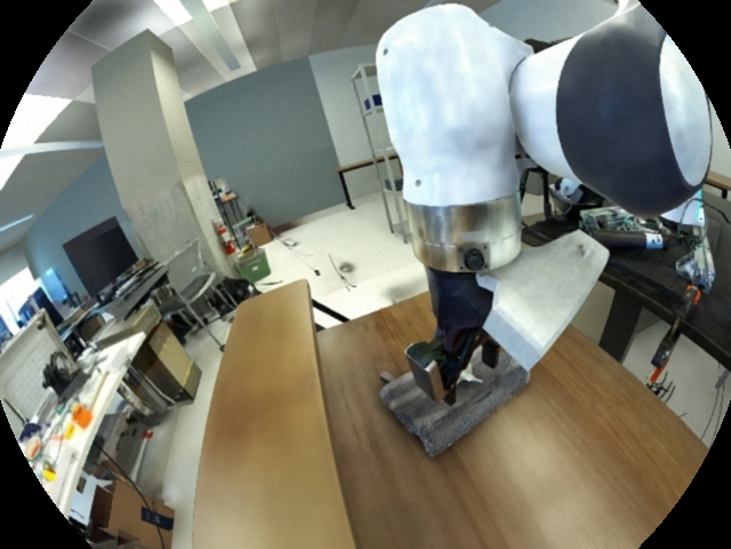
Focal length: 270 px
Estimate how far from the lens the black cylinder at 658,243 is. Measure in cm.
26.4
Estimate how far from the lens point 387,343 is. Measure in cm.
46.8
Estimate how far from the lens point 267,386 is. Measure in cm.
26.8
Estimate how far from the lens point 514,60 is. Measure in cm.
11.7
